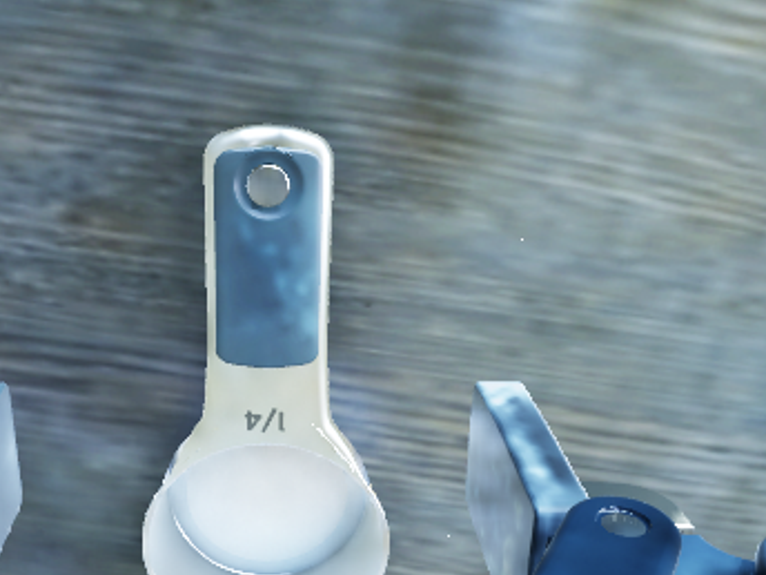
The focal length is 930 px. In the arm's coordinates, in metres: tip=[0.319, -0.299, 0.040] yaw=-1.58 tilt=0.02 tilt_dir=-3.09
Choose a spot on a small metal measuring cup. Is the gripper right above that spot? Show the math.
Small metal measuring cup: at (281, 535)
Where the gripper would land: (252, 310)
Error right in the picture ≈ 0.007 m
Error up in the picture ≈ -0.075 m
Picture right, in the arm's axes = (cos(yaw), sin(yaw)) = (cos(-1.58), sin(-1.58)) = (-0.009, -1.000)
Picture up, in the arm's axes = (-sin(yaw), cos(yaw)) = (1.000, -0.009)
Move = error right * picture right + error up * picture up = 0.007 * (-0.009, -1.000) + (-0.075) * (1.000, -0.009) = (-0.075, -0.006) m
Target = tip + move = (0.319, -0.299) + (-0.075, -0.006) = (0.244, -0.305) m
Length of the move = sqrt((-0.075)^2 + (-0.006)^2) = 0.075 m
Lined up (within 0.02 m)? 0.075 >= 0.02, so no
